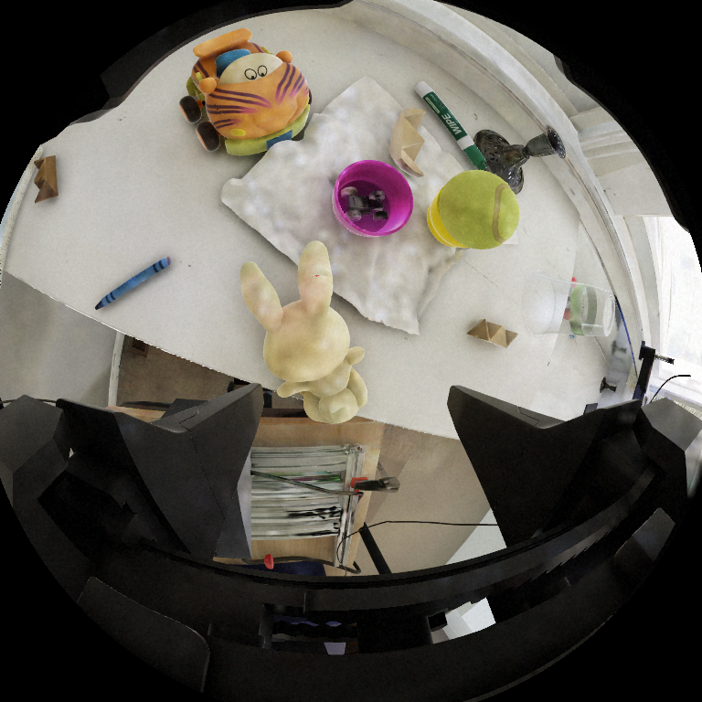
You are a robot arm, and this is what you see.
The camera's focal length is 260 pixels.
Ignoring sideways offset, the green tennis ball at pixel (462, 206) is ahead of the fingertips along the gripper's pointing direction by 2.5 in.
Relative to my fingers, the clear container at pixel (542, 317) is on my right.
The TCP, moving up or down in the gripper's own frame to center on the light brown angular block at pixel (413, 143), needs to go 6.6 in up.
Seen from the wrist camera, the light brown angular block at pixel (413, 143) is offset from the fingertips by 2.1 in right.
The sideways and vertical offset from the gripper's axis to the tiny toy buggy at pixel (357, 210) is 0.2 in right and 3.8 in up.
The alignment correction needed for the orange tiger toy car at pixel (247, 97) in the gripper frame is 2.7 in left and 7.1 in up.
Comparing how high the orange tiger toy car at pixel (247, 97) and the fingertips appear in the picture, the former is higher.
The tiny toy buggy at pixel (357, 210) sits 6.5 in from the camera.
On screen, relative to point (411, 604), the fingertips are higher.
